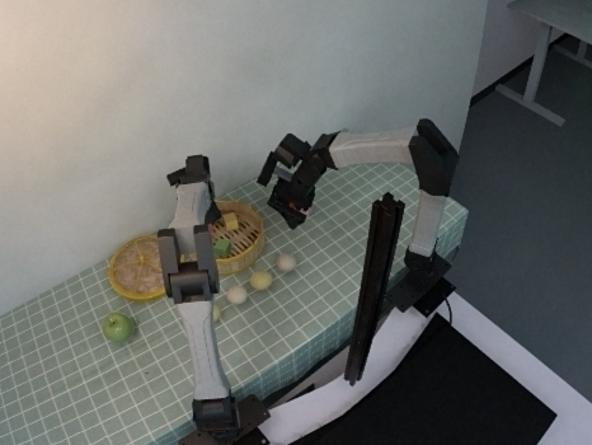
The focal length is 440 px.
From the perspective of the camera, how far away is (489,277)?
1970 mm

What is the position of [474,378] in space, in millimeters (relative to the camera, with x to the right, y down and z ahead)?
(409, 360, 900)

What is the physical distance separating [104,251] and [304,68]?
0.80m

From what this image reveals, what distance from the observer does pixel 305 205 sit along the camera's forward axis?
40.94 inches

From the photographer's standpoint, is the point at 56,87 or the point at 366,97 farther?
the point at 366,97

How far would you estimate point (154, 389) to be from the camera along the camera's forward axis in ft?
3.04

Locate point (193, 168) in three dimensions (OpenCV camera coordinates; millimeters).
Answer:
(-234, -122, 971)

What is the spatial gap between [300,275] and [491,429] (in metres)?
0.61

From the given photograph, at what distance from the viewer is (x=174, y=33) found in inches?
35.98

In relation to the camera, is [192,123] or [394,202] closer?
[394,202]

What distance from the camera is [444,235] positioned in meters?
1.23

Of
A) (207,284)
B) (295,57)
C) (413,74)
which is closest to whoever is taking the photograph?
(207,284)

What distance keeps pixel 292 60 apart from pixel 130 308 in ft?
2.73

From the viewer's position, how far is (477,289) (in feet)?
6.35

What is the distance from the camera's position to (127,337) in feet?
3.23

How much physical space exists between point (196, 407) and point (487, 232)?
186.1 cm

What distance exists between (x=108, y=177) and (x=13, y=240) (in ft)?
1.00

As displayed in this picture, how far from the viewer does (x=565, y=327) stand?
5.736 feet

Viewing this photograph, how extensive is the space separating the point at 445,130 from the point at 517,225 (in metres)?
0.66

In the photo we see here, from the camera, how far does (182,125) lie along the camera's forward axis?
42.89 inches

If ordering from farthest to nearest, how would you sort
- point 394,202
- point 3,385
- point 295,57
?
point 295,57 > point 3,385 > point 394,202

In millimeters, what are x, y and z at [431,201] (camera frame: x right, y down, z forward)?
(274, -38, 854)
